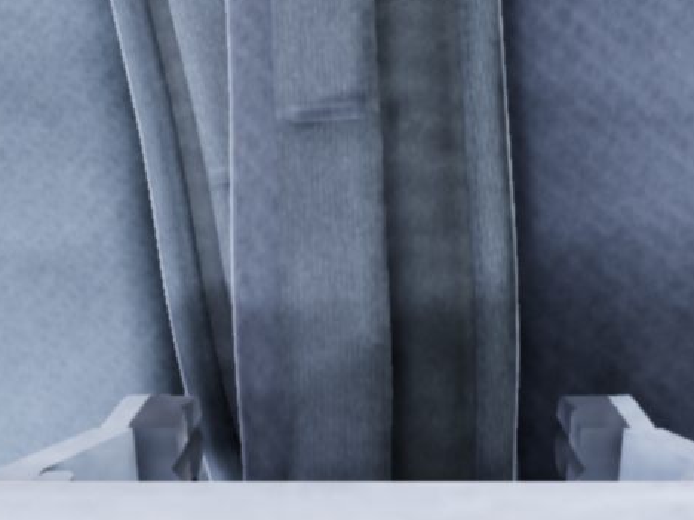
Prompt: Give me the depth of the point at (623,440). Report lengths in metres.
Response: 0.133 m.

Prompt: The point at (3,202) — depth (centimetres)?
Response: 19.6 cm.

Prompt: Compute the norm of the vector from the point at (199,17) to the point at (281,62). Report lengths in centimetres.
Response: 4.1 cm.

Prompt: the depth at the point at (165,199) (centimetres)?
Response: 17.9 cm.

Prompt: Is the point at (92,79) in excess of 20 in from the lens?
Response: Nope.

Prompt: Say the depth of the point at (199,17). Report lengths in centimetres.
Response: 18.0 cm.

